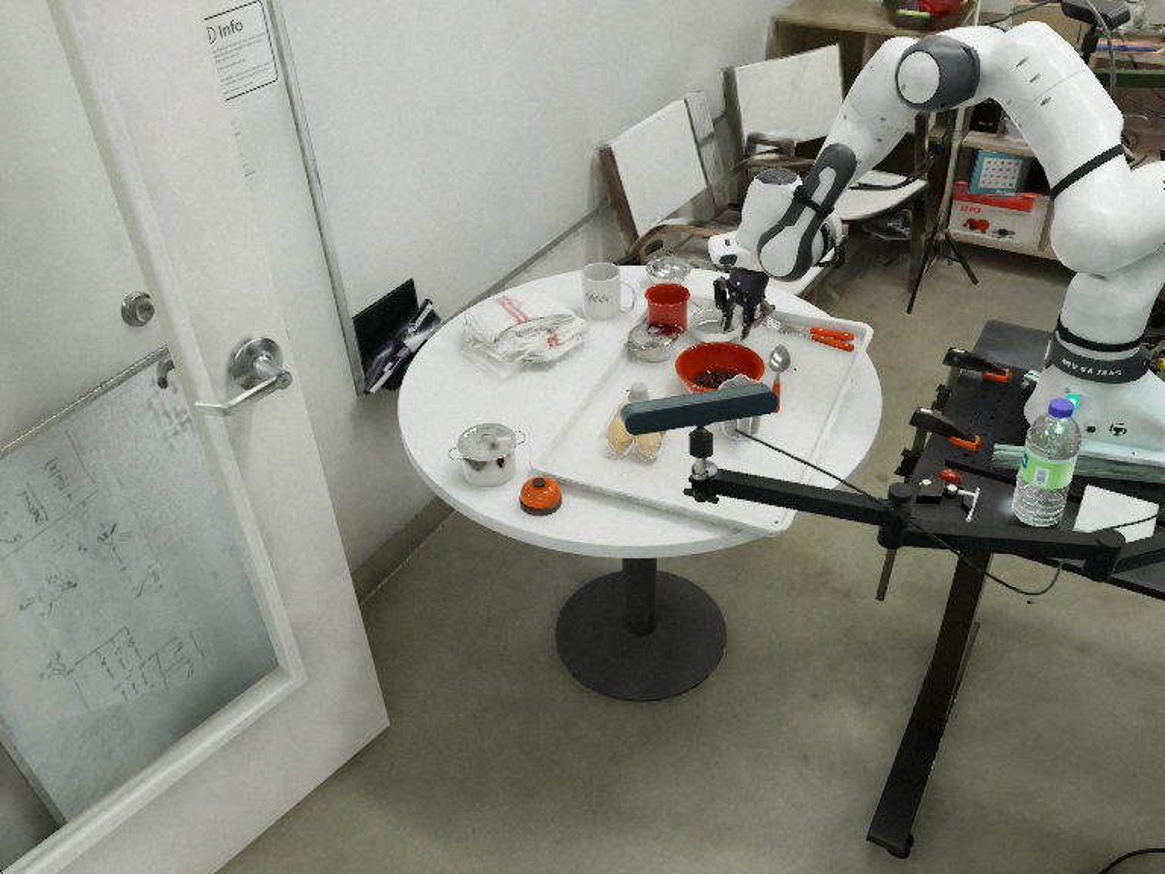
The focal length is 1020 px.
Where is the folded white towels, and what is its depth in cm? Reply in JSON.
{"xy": [489, 358], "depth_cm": 201.1}
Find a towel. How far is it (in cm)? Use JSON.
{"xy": [504, 316], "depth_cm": 199.8}
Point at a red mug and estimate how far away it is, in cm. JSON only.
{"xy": [662, 310], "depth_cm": 200.3}
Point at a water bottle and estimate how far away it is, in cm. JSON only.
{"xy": [1053, 472], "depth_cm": 135.8}
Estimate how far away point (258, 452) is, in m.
1.645
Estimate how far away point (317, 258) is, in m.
2.052
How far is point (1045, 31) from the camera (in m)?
1.354
